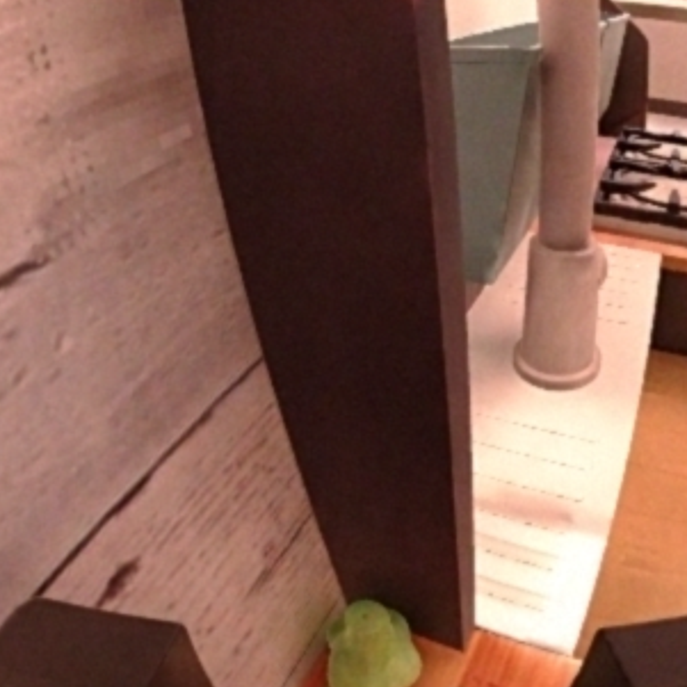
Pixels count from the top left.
For this photo, is the point at 286,217 or the green toy vegetable at 359,663 closer to the camera?
Answer:
the point at 286,217
Compare the depth of the point at 510,160 and the point at 637,478. Which is farther?
Answer:
the point at 637,478
Given the point at 302,409 and the point at 651,354, return the one farther from the camera.
Answer:
the point at 651,354
For the point at 368,405 and the point at 375,594, whose distance to the camera is larger?
Answer:
the point at 375,594
How far off is the point at 637,478 from the green toy vegetable at 359,663? Round it.
Answer:
0.26m
